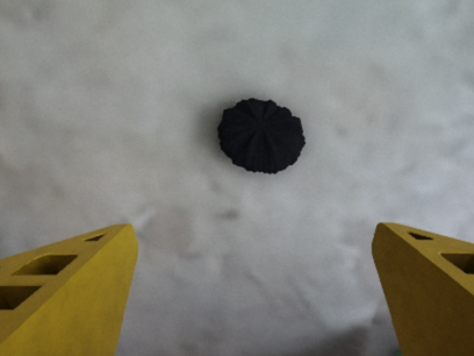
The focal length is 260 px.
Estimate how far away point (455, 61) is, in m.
0.17
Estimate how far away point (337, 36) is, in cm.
17.2
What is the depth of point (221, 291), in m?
0.21
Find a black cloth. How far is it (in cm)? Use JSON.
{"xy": [258, 141], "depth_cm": 16.7}
